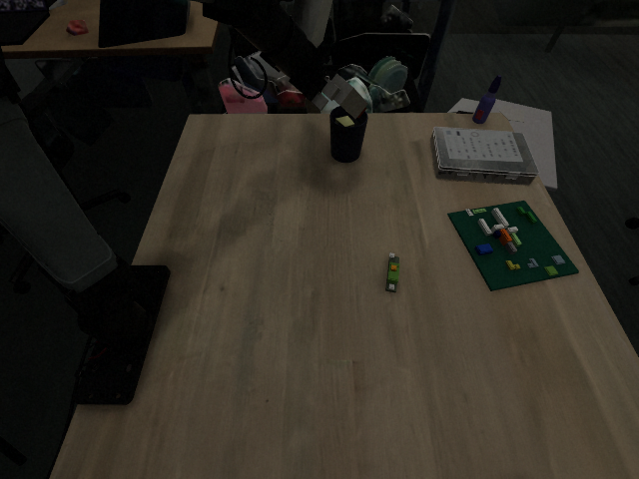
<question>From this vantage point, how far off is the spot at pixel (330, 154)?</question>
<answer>~0.689 m</answer>
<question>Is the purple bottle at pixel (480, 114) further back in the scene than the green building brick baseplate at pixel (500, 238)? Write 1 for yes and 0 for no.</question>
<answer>1</answer>
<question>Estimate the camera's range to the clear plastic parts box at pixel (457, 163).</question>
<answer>~0.629 m</answer>
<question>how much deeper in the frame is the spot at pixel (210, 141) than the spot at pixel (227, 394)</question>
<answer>~0.290 m</answer>
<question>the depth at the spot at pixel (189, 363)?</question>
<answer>~0.442 m</answer>
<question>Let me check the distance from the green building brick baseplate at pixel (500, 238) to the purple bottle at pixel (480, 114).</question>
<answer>~0.338 m</answer>
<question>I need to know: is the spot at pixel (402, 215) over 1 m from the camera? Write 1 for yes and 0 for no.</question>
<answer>0</answer>
